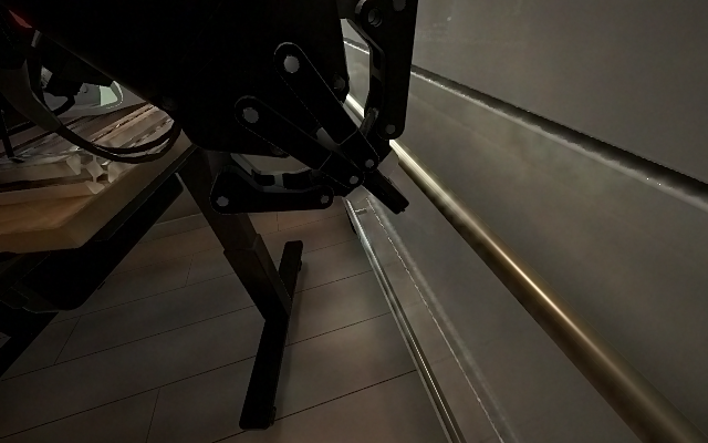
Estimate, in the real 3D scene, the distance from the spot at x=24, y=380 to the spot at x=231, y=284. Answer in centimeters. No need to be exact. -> 69 cm
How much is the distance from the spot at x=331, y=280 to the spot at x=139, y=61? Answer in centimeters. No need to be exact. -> 103 cm
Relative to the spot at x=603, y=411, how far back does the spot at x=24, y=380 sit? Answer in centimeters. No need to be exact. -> 79 cm
